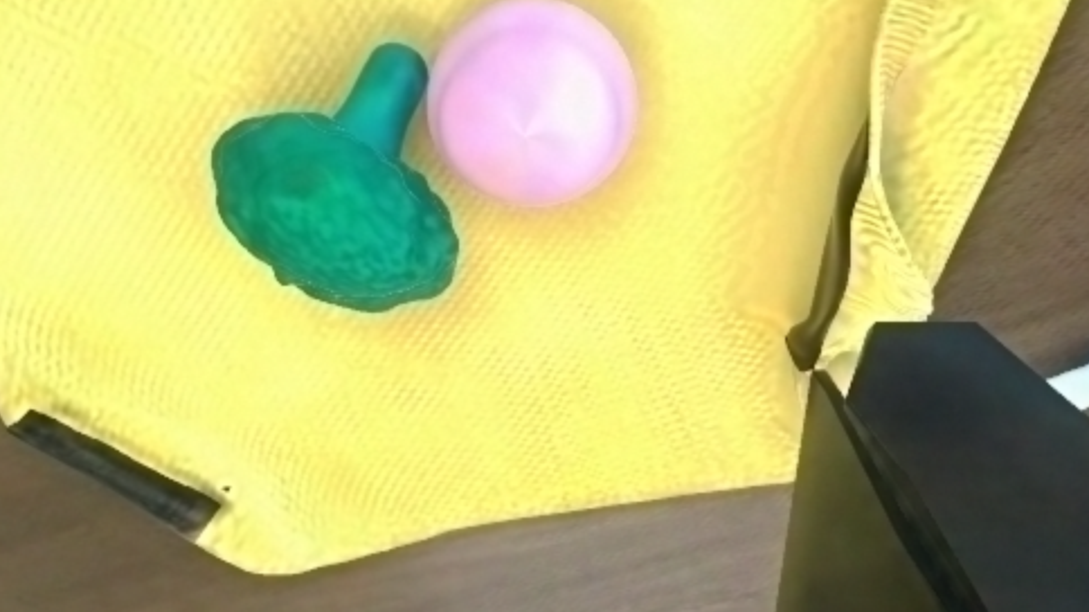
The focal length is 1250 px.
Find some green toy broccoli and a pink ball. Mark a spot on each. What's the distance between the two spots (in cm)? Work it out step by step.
Green toy broccoli: pixel (289, 210), depth ≈ 23.7 cm
Pink ball: pixel (559, 127), depth ≈ 23.3 cm
Gap in the image plane ≈ 5.3 cm
Depth gap = 23.7 - 23.3 = 0.4 cm
Total distance = √(gap in the image plane² + depth gap²) = √(5.3² + 0.4²) = 5.3 cm
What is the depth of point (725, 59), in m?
0.261
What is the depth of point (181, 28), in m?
0.280
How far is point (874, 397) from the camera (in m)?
0.064
